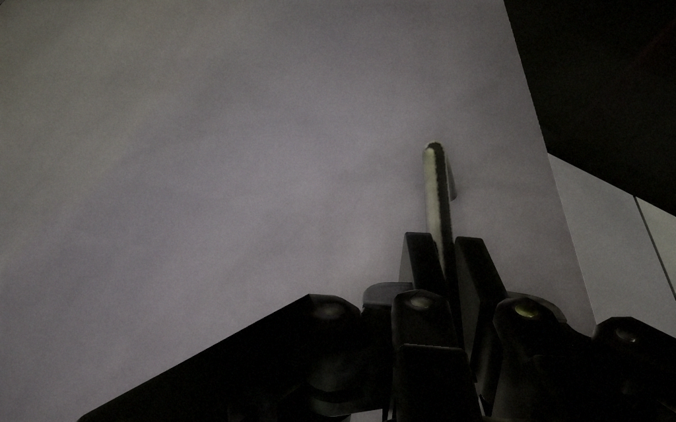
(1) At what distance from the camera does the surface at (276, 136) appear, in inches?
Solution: 11.2 in.
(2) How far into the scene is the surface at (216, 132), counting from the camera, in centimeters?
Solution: 30.2 cm.
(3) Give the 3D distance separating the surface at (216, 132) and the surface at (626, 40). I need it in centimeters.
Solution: 79.2 cm.
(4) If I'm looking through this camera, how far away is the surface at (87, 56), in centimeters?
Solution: 42.0 cm.
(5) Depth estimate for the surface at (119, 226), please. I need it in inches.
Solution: 10.7 in.
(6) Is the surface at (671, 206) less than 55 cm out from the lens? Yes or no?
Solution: No.
